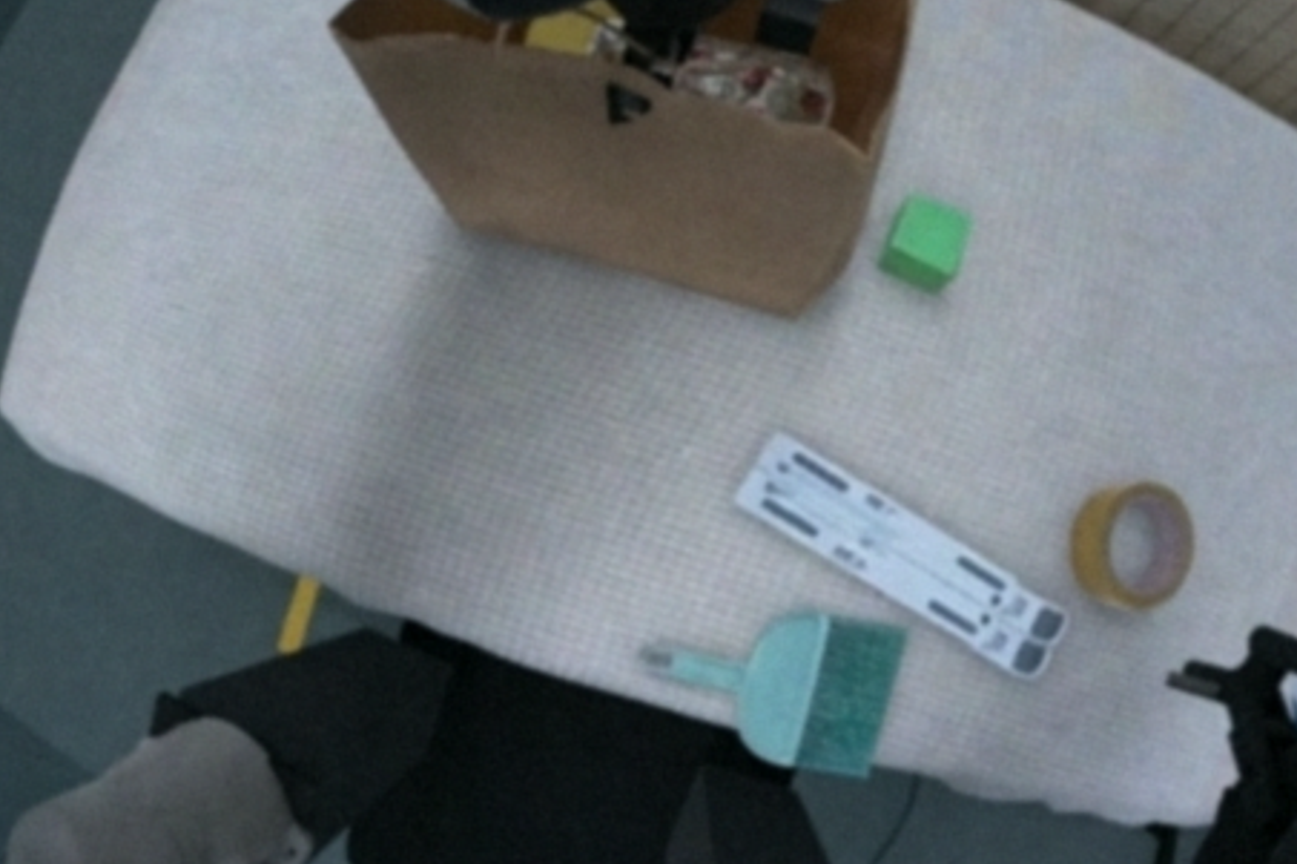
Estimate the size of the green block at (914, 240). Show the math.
Actual size ≈ 5.8 cm
Edges: (889, 230), (961, 259)
Size in the image = √((961 - 889)² + (259 - 230)²) = 78 px
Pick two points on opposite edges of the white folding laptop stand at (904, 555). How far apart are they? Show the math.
Actual size ≈ 6.0 cm
Edges: (883, 590), (925, 522)
Size in the image = √((925 - 883)² + (590 - 522)²) = 80 px
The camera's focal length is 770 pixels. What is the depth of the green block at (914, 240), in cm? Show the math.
Distance = focal length · actual size / size in the image = 770 · 5.8 / 78 = 57.3 cm
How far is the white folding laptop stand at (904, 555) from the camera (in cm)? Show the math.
Distance = focal length · actual size / size in the image = 770 · 6.0 / 80 = 57.8 cm
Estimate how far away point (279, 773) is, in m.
0.52
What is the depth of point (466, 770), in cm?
107.4
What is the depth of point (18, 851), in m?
0.28
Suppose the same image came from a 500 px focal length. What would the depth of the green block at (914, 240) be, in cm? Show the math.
Distance = focal length · actual size / size in the image = 500 · 5.8 / 78 = 37.2 cm
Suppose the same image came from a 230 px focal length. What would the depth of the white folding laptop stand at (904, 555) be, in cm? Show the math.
Distance = focal length · actual size / size in the image = 230 · 6.0 / 80 = 17.2 cm
